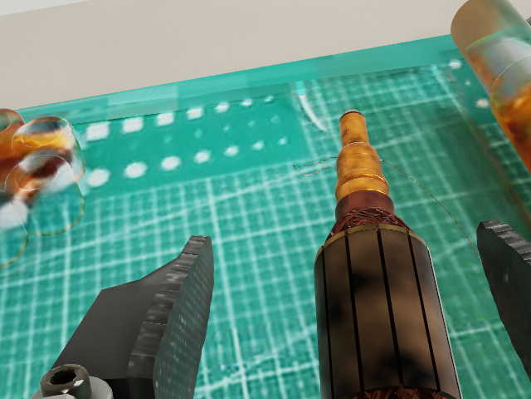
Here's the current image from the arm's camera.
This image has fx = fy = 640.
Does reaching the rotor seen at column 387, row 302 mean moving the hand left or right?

right

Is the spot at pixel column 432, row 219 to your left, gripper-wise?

no

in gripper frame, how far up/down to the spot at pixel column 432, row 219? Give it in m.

0.018 m down

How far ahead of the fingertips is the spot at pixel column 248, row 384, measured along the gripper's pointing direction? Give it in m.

approx. 0.020 m

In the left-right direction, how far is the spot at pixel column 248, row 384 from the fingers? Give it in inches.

0.9 in to the left

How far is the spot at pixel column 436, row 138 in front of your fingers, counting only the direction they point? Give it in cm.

approx. 10.5 cm

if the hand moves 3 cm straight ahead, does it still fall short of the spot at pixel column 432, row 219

yes

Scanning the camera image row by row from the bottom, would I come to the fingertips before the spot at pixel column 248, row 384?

no

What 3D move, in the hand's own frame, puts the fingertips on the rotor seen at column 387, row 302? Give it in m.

0.012 m to the right, 0.017 m down and 0.008 m forward

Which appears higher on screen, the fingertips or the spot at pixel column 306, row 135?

the spot at pixel column 306, row 135

